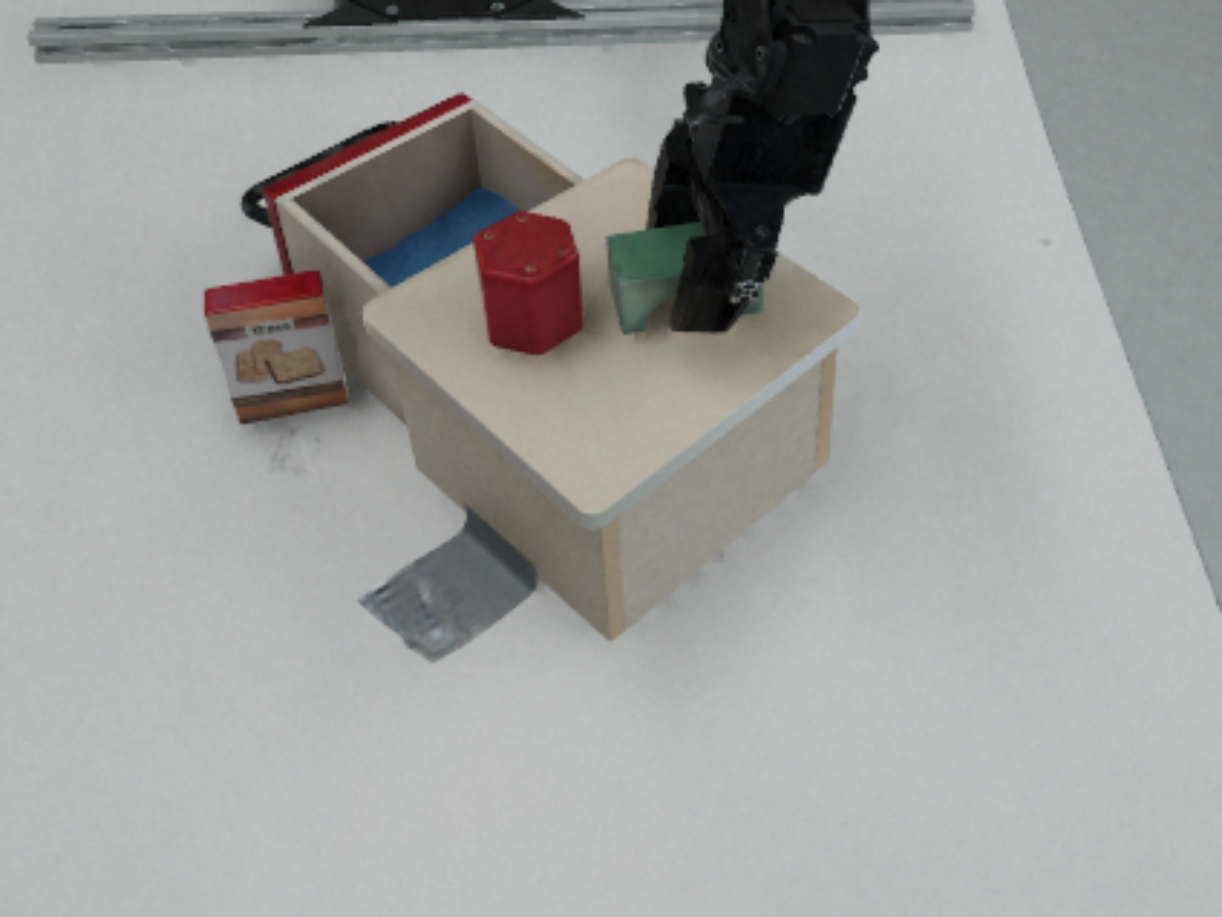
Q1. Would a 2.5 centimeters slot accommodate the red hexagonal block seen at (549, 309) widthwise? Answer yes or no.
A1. No.

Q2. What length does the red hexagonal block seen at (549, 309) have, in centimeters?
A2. It's about 5.8 centimeters long.

